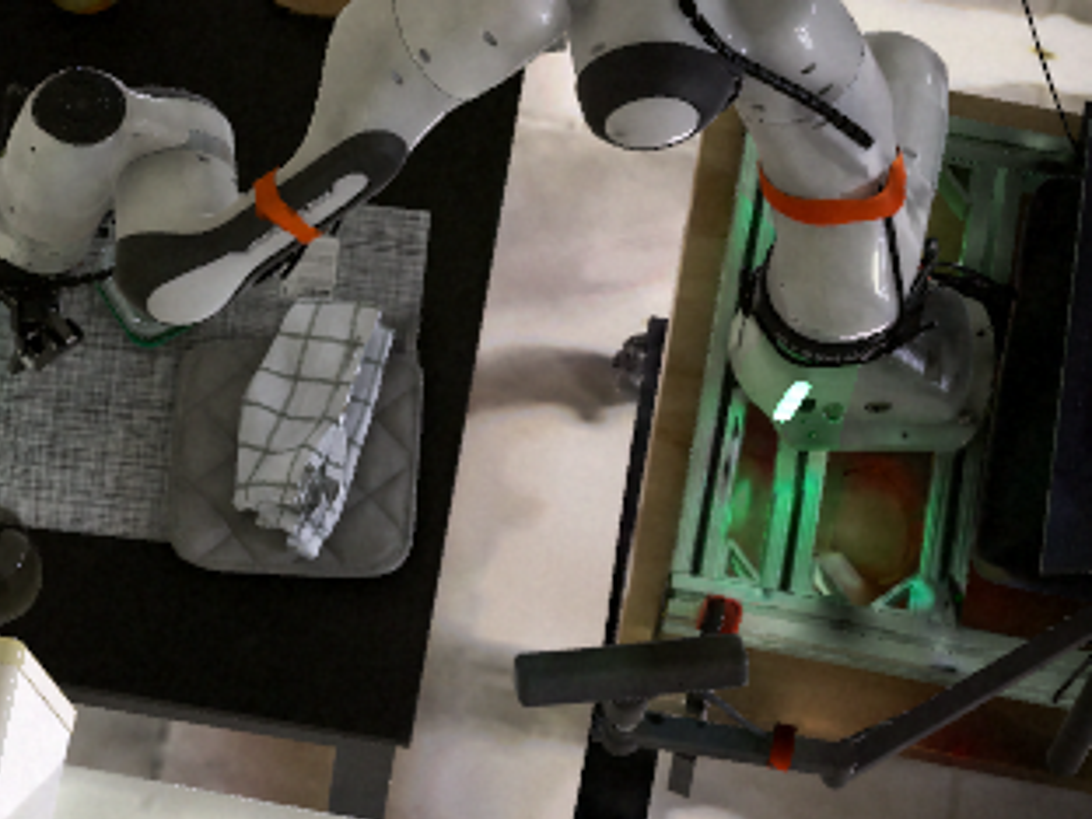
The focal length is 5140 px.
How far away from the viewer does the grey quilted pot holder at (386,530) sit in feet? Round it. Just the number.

14

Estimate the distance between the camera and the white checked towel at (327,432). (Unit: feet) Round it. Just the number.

14

